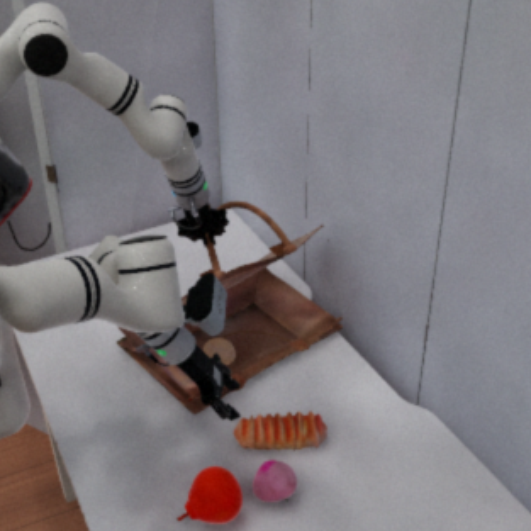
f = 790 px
Looking at the pink toy fruit @ 280,480, how wide is it (meters)?
about 0.065m

Measure how far the pink toy fruit @ 280,480 and the red orange toy fruit @ 209,504 are from each other. Measure in meters.
about 0.118m

Any idea how wide the red orange toy fruit @ 209,504 is (meters)?
about 0.077m

i need the depth for the pink toy fruit @ 280,480
Measure in meters.
about 1.181m

